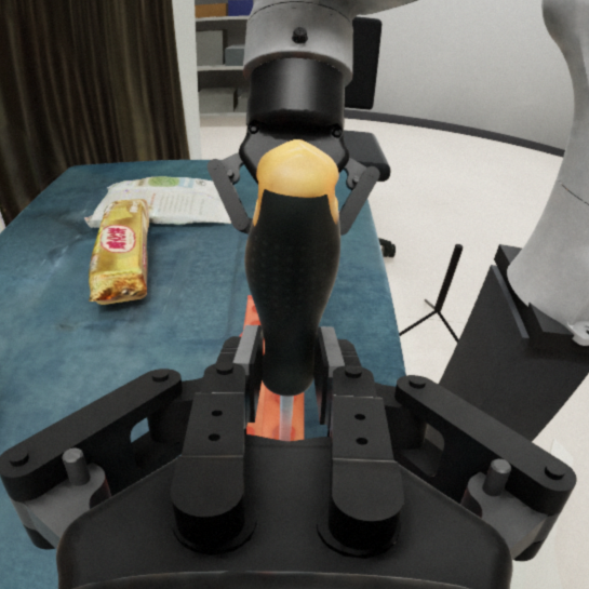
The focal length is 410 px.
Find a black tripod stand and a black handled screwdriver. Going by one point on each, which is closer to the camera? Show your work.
Black tripod stand: at (452, 265), depth ≈ 115.1 cm
Black handled screwdriver: at (306, 209), depth ≈ 10.1 cm
Compare the depths: 10.1 < 115.1
Closer to the camera: black handled screwdriver
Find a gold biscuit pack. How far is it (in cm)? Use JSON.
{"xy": [125, 246], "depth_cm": 41.9}
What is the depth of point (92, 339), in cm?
38.4
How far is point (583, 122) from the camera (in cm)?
29.0
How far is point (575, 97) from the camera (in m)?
0.295
